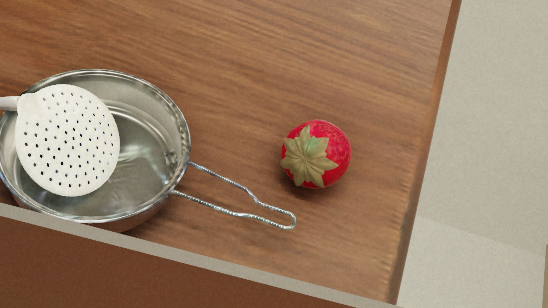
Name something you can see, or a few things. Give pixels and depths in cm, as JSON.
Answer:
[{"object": "red strawberry", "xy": [308, 150], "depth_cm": 45.3}, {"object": "white skimmer", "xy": [32, 111], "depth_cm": 43.3}]

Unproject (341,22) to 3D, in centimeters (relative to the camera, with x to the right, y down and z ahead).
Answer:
(4.7, -9.3, 56.1)

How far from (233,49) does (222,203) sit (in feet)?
0.378

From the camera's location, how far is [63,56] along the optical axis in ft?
1.651

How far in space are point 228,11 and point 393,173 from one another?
159mm

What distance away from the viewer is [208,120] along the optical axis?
1.627ft

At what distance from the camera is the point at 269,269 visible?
0.449m

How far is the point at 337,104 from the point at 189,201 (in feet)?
0.391

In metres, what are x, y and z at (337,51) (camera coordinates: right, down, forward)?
(0.043, -0.070, 0.545)

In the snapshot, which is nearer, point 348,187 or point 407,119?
point 348,187

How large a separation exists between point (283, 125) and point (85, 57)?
12.5 centimetres

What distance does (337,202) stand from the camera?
0.479 metres

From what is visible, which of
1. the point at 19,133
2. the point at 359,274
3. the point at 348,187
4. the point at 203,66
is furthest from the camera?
the point at 203,66

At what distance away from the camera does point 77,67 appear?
50.1 centimetres

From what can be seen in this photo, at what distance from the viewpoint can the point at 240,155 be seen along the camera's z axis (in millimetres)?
486

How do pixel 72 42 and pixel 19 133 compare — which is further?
pixel 72 42

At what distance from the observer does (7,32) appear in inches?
19.92

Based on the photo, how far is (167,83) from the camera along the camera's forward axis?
1.659 ft
